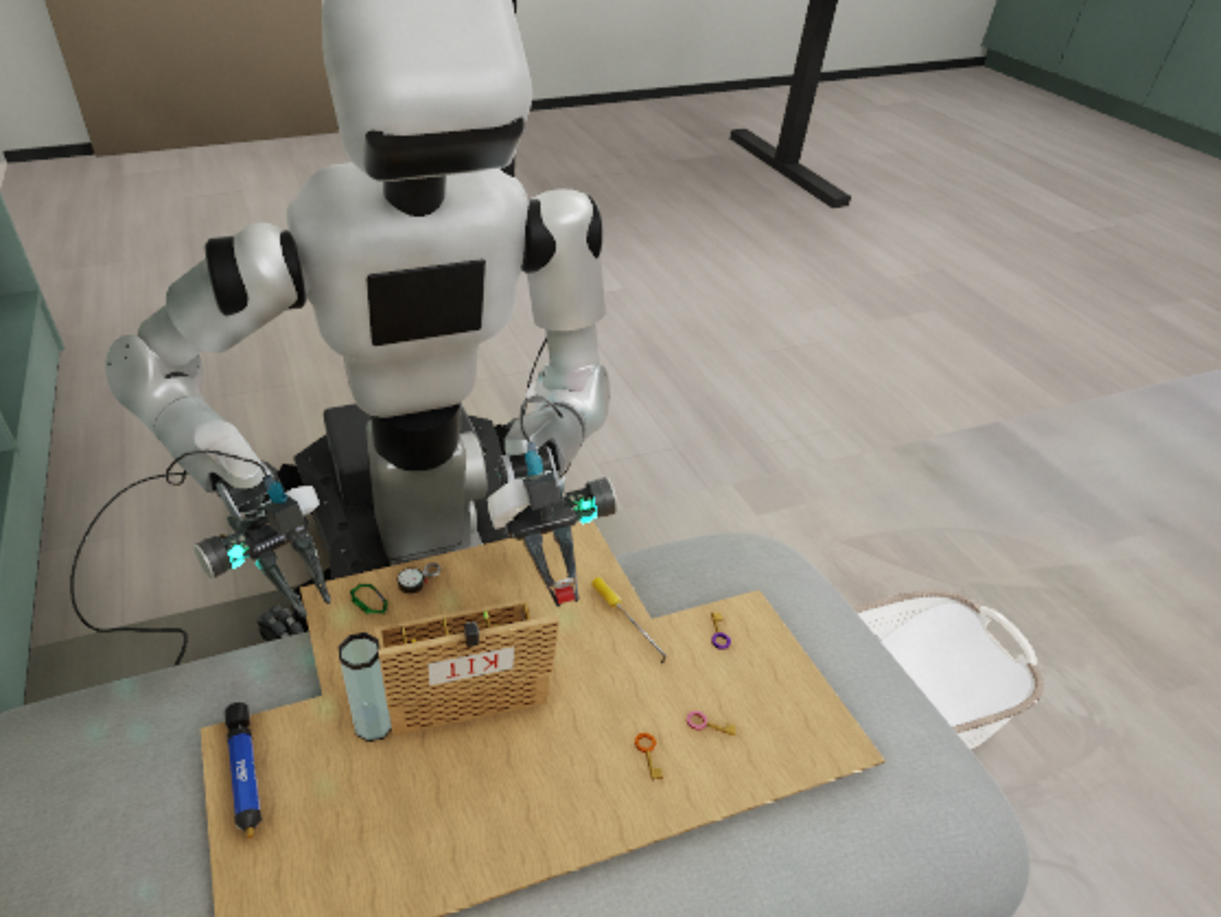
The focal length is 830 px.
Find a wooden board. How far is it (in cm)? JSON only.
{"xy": [456, 786], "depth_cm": 83.8}
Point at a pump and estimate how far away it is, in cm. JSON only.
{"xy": [239, 760], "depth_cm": 83.1}
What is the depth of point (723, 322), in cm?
227.2
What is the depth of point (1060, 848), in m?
1.204
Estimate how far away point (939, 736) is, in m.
0.941
